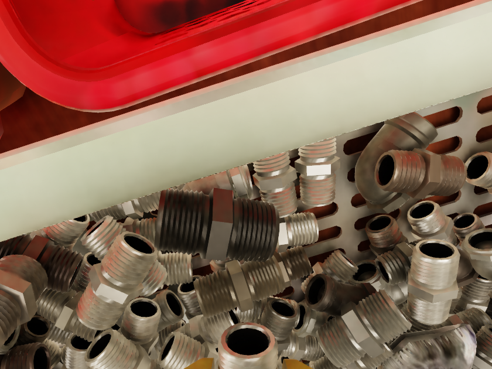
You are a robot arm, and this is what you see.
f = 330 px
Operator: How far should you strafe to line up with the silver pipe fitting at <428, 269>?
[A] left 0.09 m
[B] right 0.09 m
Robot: B
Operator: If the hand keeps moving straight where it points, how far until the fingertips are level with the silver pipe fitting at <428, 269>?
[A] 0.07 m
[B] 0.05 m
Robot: B
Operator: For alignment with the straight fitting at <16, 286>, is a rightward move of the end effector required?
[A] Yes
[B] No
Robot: B
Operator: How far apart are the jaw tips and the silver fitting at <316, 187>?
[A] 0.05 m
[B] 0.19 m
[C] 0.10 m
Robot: C
